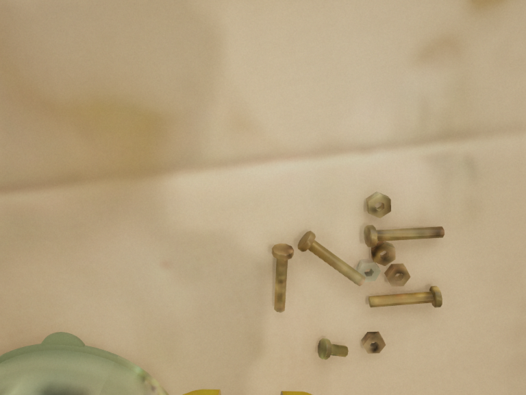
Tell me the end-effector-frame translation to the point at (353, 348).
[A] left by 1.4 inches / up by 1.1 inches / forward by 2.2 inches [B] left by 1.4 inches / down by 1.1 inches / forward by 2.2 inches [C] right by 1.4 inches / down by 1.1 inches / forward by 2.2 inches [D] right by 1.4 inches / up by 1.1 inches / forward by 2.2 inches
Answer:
[C]
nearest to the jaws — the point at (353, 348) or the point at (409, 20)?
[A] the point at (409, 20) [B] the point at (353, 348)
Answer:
[B]
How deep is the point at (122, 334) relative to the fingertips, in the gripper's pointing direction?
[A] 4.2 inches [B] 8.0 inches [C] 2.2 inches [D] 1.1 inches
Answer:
[C]
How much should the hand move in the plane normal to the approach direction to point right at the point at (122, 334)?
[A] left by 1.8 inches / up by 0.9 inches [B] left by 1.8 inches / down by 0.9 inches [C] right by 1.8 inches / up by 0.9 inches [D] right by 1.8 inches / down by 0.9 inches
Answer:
[B]
